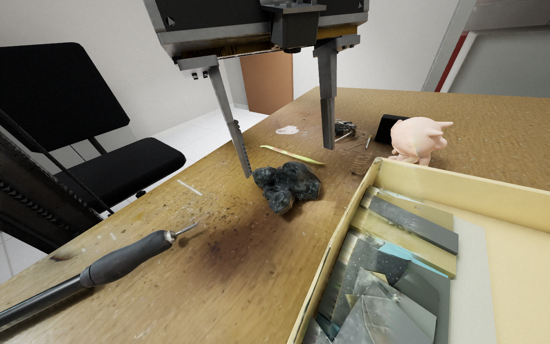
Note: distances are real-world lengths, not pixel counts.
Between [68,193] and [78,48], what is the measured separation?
0.83 meters

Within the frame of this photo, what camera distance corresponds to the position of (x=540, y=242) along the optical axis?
14.2cm

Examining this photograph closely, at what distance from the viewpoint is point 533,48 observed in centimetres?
46.8

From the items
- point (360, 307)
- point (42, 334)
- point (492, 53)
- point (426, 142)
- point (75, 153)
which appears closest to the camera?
point (360, 307)

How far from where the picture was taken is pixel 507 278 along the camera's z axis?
4.92 inches

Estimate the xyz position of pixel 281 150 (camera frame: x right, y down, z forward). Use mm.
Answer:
(11, -36, 286)

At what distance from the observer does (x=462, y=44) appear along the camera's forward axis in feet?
2.25

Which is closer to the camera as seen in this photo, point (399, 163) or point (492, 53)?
point (399, 163)

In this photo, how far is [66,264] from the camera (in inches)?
6.55

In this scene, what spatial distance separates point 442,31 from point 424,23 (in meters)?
0.13

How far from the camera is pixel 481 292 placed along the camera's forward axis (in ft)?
0.39

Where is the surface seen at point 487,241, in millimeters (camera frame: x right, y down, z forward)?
(184, 61, 146)

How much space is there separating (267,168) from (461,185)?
194 millimetres

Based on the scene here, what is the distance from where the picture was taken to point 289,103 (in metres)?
0.49

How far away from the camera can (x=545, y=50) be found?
459 millimetres

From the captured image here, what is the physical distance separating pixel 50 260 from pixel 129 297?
4.50 inches

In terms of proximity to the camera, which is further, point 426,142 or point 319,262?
point 426,142

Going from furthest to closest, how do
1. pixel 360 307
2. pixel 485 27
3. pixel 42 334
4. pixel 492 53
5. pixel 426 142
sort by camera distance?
pixel 485 27 → pixel 492 53 → pixel 426 142 → pixel 42 334 → pixel 360 307

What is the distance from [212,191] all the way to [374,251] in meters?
0.19

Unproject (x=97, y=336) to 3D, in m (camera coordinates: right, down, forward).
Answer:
(-0.129, 0.119, 0.122)

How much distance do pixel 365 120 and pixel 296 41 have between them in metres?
0.32

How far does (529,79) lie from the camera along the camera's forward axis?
0.50m

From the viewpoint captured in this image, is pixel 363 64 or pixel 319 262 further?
pixel 363 64
